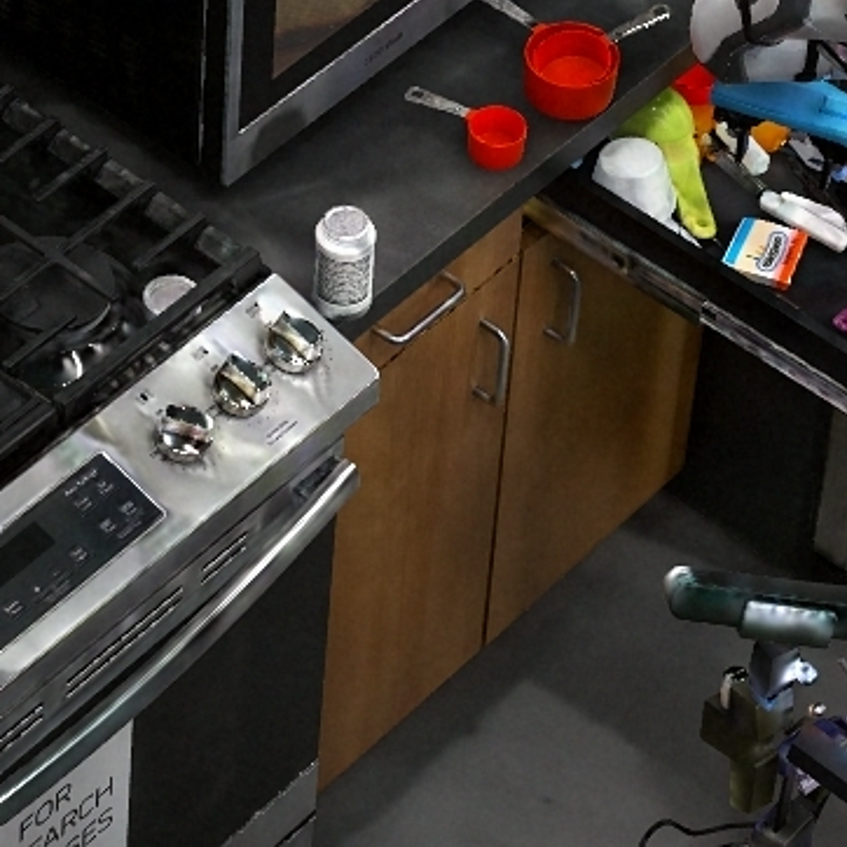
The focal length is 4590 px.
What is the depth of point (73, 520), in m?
3.810
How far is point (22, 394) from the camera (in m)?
3.854
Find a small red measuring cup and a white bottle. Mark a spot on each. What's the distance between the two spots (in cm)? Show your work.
Small red measuring cup: pixel (501, 125), depth ≈ 425.4 cm
White bottle: pixel (354, 232), depth ≈ 401.4 cm
Difference in the image plane ≈ 15.8 cm
Depth difference = 425.4 − 401.4 = 24.0 cm
Straight-line distance = √(difference in the image plane² + depth difference²) = √(15.8² + 24.0²) = 28.7 cm
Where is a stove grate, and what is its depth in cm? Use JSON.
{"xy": [129, 186], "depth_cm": 404.9}
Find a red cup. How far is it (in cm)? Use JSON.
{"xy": [579, 62], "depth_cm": 432.2}
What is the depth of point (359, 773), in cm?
481.3
